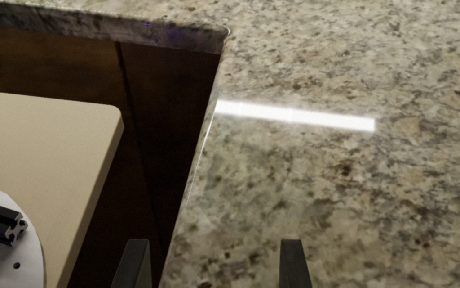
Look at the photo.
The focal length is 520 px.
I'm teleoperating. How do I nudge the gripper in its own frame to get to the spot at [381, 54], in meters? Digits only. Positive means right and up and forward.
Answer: 0.142, 0.022, 0.303
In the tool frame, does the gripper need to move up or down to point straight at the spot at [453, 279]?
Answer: down
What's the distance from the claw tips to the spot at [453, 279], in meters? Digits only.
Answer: 0.208
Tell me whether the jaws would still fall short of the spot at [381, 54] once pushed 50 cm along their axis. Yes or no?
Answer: no
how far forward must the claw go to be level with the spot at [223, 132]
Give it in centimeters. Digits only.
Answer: 22.4
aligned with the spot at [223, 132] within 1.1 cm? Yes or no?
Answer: no
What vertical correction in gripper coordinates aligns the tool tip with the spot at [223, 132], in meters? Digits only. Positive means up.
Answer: -0.026
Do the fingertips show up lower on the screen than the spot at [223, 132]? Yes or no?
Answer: yes
